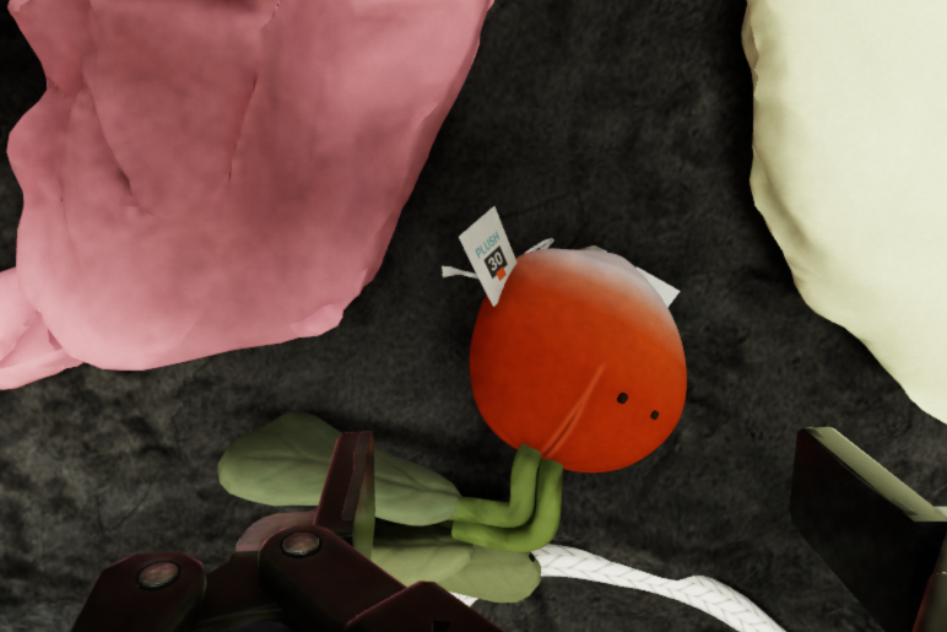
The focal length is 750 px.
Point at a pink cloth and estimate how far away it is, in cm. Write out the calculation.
Position in the image: (324, 85)
Edge pixels: (19, 29), (459, 92)
Span in the image = √((459 - 19)² + (92 - 29)²) = 444 px
True span ≈ 13.1 cm
Distance from the camera = focal length · true span / span in the image = 750 · 13.1 / 444 = 22.1 cm
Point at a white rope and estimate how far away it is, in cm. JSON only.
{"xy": [704, 594], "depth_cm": 30.7}
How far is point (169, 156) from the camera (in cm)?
20.2
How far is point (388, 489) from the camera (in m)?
0.257
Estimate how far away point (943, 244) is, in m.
0.235
